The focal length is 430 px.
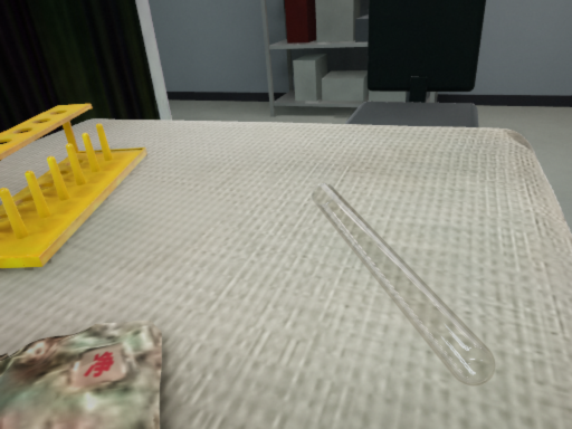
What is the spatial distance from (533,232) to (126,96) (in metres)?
0.883

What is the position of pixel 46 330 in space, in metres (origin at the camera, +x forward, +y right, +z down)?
(0.245, -0.137, 0.066)

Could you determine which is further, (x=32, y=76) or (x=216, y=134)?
(x=32, y=76)

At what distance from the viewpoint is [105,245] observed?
0.326m

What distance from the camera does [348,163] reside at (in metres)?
0.438

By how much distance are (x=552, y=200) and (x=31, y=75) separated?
0.899 metres

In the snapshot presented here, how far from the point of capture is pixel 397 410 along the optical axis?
184 millimetres

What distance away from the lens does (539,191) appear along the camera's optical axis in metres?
0.354

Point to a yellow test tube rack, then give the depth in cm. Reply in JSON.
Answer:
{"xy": [70, 205], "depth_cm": 37.9}

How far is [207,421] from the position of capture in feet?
0.608

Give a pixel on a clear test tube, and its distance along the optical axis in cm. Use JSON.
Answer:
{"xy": [478, 366], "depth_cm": 18.1}

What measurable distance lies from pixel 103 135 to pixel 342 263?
0.320 metres

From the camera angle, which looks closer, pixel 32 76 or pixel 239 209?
pixel 239 209

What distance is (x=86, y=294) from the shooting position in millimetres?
272

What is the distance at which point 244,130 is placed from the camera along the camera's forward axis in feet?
1.867

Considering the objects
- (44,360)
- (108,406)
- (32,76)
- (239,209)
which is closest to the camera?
(108,406)

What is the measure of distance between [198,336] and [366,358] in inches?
3.54

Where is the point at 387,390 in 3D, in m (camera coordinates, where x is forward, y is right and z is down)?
(0.193, 0.046, 0.079)

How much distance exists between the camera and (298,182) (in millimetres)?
404
